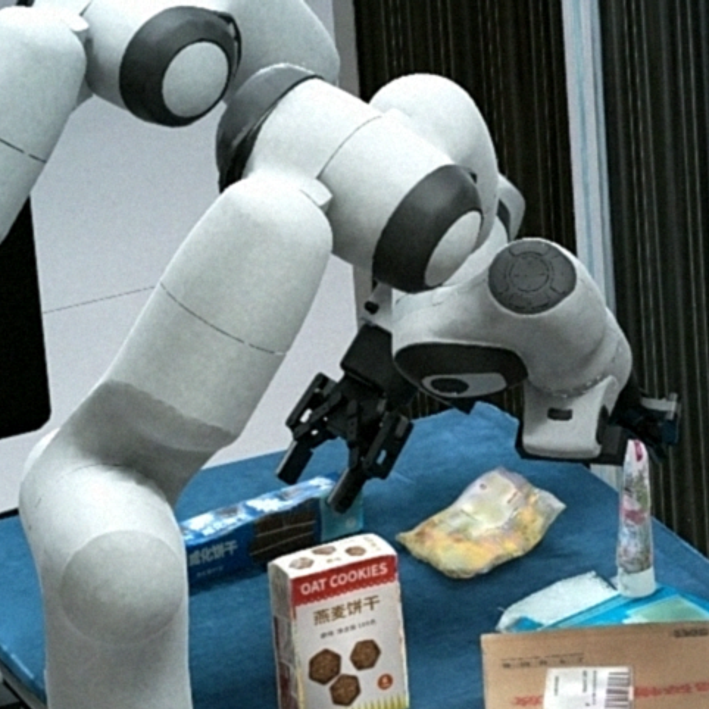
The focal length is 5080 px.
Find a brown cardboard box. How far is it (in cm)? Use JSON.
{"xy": [537, 692], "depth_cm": 415.8}
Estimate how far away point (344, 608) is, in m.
4.250
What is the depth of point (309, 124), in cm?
381.1
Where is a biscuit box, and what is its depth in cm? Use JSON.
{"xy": [347, 597], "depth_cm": 424.8}
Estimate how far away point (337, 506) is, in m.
4.609
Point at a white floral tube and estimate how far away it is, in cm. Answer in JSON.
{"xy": [636, 483], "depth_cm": 443.4}
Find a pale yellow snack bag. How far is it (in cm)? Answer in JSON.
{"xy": [492, 519], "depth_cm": 459.6}
